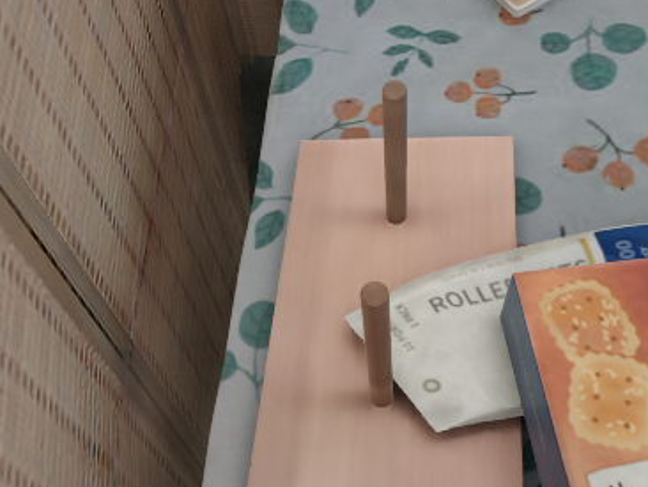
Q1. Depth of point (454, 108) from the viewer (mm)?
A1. 629 millimetres

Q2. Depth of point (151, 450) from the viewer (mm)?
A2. 775 millimetres

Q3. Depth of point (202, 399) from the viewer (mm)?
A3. 1020 millimetres

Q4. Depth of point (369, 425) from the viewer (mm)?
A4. 481 millimetres

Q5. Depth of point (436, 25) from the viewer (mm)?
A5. 679 millimetres

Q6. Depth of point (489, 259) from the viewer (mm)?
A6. 502 millimetres

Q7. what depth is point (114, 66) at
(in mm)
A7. 780 millimetres

